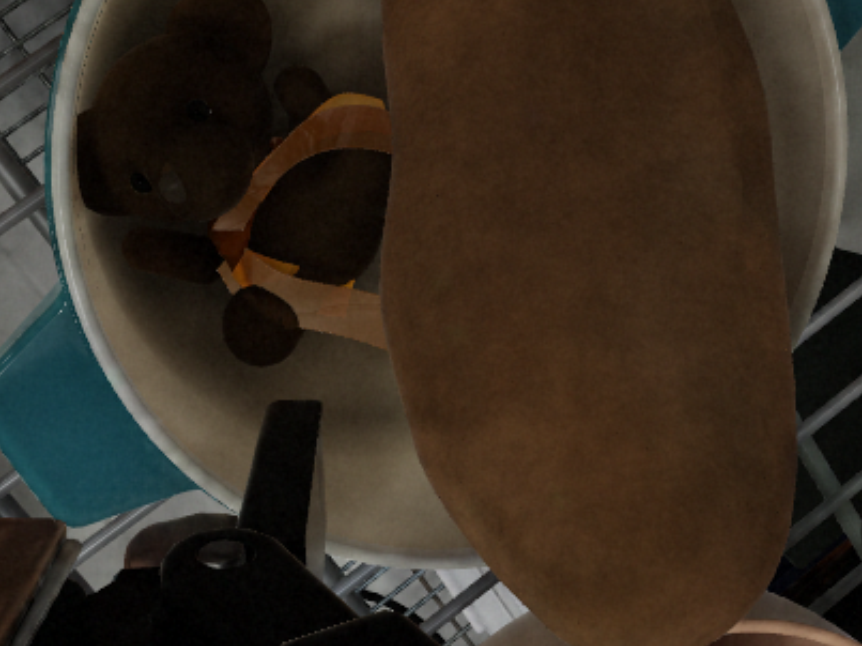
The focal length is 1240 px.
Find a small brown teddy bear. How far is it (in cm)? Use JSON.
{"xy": [193, 114], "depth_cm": 20.2}
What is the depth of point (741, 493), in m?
0.16
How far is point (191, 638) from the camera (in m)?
0.11
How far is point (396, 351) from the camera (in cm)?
19.0
